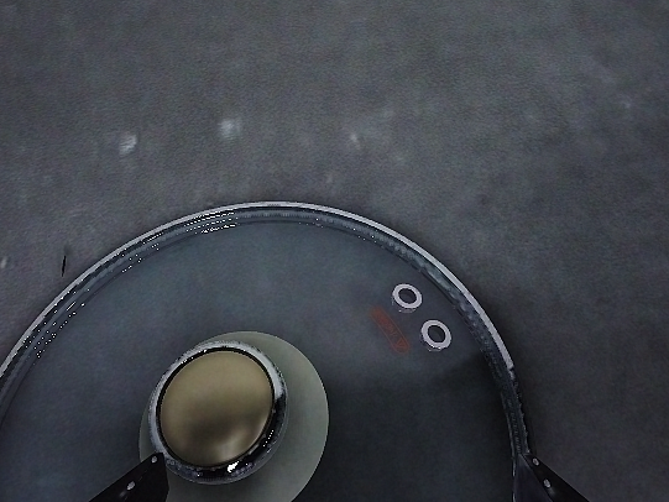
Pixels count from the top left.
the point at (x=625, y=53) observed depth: 12.7 inches.
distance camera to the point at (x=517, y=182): 10.7 inches.
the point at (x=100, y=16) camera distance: 14.6 inches.
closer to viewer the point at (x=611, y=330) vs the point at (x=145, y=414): The point at (x=145, y=414).
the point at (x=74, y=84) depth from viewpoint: 13.1 inches.
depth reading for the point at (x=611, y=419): 8.1 inches.
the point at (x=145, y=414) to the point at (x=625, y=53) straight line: 14.5 inches.
